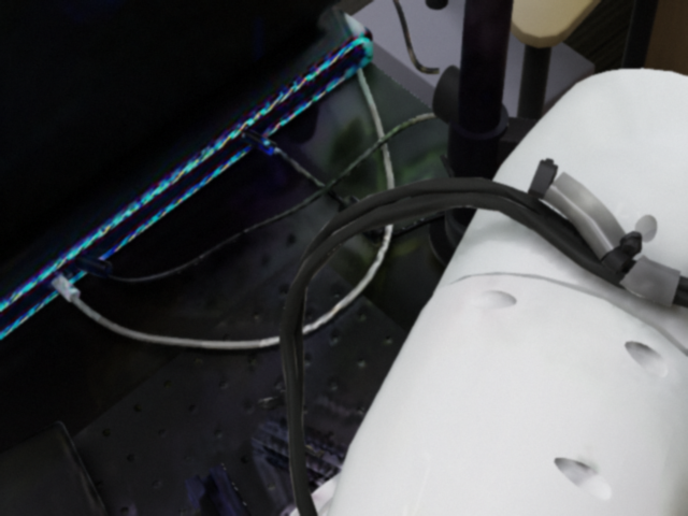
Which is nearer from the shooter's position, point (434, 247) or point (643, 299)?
point (643, 299)

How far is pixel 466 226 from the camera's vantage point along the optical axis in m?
0.950

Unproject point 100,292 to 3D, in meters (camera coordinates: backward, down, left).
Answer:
(-0.967, 0.024, 0.169)

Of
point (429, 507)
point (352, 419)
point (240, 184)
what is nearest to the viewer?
point (429, 507)

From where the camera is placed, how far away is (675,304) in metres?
0.439

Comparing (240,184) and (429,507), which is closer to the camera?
(429,507)

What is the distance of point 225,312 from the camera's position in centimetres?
95.5

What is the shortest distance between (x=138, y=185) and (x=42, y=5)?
0.761 ft

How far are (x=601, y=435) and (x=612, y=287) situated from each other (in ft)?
0.166

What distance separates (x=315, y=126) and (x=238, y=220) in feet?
0.339

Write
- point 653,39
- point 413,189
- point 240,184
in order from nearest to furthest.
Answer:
point 413,189, point 240,184, point 653,39

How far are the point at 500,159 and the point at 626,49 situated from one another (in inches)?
34.61

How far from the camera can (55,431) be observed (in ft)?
2.786

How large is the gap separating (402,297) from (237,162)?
17.0 cm

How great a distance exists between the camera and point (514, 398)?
16.48 inches

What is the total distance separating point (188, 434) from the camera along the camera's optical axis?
2.913 ft

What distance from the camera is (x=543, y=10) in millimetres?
1349

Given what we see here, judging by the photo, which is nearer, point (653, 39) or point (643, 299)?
point (643, 299)

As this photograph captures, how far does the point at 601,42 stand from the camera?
210.1 centimetres

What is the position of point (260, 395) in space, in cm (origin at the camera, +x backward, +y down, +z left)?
(-90.3, 8.9, 5.4)

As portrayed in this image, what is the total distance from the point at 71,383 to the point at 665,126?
0.554m

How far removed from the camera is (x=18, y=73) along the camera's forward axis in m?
0.792

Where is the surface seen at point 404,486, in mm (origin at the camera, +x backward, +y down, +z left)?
(-413, 68, -18)
